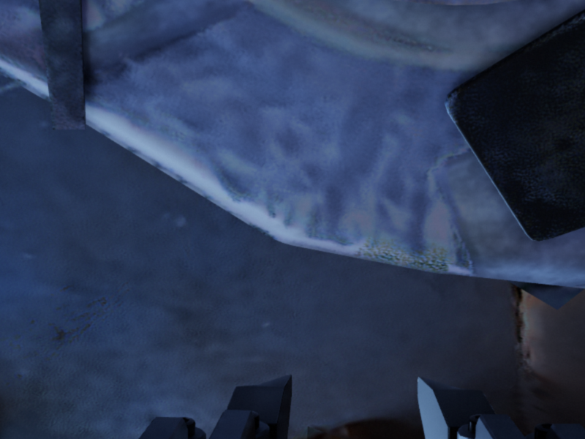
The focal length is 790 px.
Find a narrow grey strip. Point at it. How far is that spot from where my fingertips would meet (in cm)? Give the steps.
Where the fingertips would meet: at (354, 386), depth: about 22.8 cm
Narrow grey strip: at (63, 101), depth: about 38.2 cm
Ahead = object depth - fingertip depth = 38.2 - 22.8 = 15.4 cm
Right of the fingertips: about -13.5 cm
Down from the fingertips: about -9.9 cm
Straight-line distance = sqrt(ahead^2 + right^2 + down^2) = sqrt(15.4^2 + (-13.5)^2 + (-9.9)^2) = 22.7 cm
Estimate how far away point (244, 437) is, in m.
0.14
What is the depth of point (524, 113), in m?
0.38
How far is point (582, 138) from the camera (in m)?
0.39
